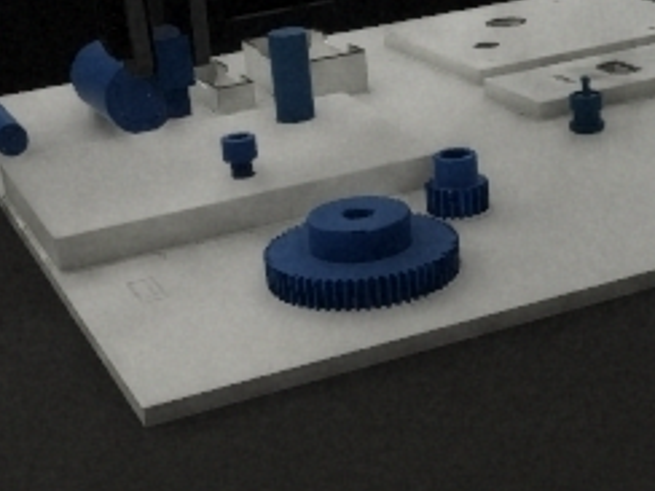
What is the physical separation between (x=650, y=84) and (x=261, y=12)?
14.15 inches

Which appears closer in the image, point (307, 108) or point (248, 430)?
point (248, 430)

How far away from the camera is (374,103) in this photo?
647 millimetres

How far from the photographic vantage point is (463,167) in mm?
490

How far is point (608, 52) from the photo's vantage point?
26.49 inches

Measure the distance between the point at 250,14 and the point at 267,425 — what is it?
560 millimetres

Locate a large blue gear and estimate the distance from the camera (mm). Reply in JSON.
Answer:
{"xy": [320, 269], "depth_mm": 436}

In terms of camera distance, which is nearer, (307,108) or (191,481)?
(191,481)

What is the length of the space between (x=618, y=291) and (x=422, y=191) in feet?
0.367

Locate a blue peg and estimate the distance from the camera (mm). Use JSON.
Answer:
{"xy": [288, 97], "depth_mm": 575}

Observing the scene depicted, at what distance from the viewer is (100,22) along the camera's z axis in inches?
17.74

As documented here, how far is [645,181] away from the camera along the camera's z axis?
20.14 inches

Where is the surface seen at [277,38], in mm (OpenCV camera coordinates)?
(-20, -83, 567)

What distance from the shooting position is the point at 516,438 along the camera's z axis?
35.9 centimetres

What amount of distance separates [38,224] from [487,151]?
0.179 metres

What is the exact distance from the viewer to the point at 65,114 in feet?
2.242

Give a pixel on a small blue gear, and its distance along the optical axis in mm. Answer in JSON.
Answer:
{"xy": [463, 178], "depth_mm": 491}

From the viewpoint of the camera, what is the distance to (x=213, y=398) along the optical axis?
1.279 feet

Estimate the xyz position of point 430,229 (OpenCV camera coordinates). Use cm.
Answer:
(3.4, -0.5, 45.9)
